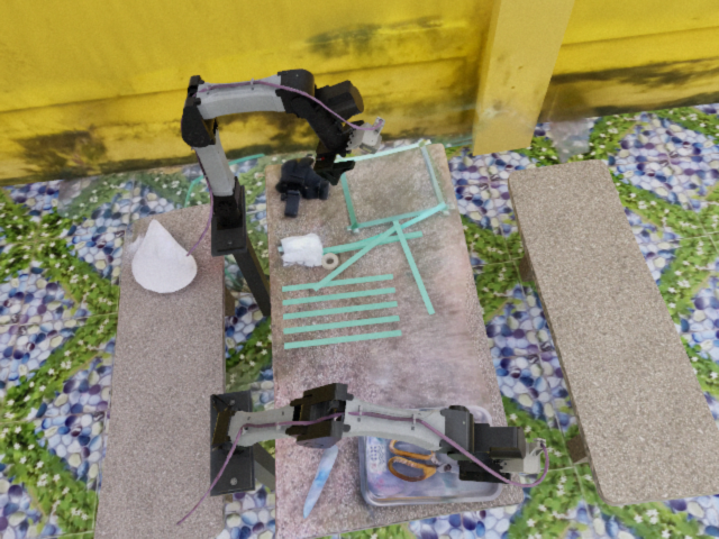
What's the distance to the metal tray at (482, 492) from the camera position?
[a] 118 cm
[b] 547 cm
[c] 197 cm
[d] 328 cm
a
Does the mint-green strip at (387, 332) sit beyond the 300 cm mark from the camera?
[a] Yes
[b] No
b
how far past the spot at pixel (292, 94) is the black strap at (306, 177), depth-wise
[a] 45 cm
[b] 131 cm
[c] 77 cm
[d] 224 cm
a
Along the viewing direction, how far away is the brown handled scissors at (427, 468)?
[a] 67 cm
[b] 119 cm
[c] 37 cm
b
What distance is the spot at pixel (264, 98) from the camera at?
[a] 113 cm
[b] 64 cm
a
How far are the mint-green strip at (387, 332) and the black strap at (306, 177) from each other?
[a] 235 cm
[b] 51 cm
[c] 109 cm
b
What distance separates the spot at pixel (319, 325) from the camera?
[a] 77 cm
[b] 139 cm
b
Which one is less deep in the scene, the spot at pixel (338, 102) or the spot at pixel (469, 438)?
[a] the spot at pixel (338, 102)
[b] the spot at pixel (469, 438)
b
